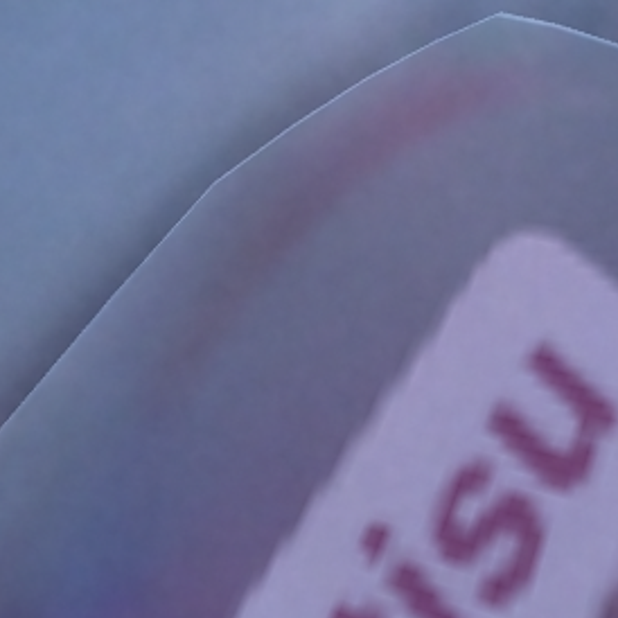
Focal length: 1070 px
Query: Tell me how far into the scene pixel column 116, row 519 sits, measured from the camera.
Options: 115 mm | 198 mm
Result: 115 mm
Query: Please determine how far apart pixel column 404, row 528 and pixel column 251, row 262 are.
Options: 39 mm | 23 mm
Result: 39 mm
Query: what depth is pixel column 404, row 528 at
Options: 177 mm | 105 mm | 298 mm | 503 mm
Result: 105 mm
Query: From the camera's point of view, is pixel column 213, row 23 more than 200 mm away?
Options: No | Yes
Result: No
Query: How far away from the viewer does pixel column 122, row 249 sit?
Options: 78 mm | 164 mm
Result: 164 mm
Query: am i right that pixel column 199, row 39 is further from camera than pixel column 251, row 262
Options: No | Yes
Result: Yes
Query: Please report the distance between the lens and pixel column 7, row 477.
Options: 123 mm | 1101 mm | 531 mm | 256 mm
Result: 123 mm
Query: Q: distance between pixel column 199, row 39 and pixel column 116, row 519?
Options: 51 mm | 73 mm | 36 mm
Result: 73 mm
